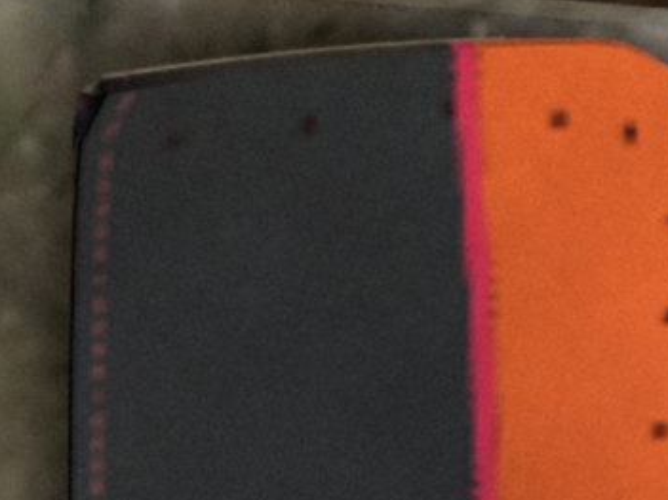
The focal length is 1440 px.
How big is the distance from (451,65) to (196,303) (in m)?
0.037

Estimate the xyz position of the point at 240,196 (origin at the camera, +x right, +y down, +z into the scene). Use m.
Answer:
(-0.010, -0.006, 0.152)

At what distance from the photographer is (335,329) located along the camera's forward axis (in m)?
0.156

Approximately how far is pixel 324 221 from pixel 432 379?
0.021 metres

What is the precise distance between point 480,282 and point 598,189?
0.053 ft

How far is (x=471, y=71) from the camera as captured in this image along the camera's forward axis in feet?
0.485

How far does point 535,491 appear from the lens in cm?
15.9

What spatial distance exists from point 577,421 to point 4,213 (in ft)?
0.222

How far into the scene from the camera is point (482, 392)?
15.7 cm

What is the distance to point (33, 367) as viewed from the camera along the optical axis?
16.6 centimetres

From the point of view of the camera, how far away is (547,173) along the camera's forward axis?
5.94 inches

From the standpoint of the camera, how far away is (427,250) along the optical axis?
0.504 ft

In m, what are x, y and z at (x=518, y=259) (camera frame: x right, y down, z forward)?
(0.020, 0.001, 0.153)

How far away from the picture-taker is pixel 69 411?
160mm

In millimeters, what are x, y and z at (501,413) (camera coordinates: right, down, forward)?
(18, 18, 157)

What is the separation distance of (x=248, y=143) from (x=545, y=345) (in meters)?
0.039

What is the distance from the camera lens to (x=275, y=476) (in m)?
0.161

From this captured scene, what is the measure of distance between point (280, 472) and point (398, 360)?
0.018m
